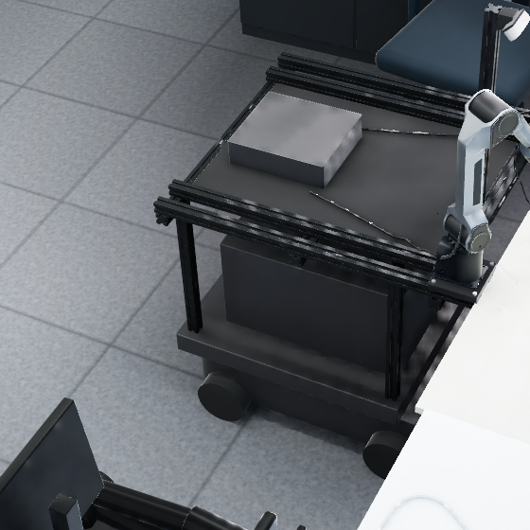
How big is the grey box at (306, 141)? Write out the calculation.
Physical size ≈ 27.6 cm
Endpoints: (242, 123), (349, 153)
Size in pixels = √((349 - 242)² + (153 - 123)²) = 111 px
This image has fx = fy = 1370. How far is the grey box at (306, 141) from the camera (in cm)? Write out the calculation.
Distance = focal length · physical size / size in pixels = 1370 · 27.6 / 111 = 340.6 cm
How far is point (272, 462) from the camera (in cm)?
364.6
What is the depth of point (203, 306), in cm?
374.9
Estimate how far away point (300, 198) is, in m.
3.295
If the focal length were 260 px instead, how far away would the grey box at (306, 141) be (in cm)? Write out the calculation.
Distance = focal length · physical size / size in pixels = 260 · 27.6 / 111 = 64.6 cm
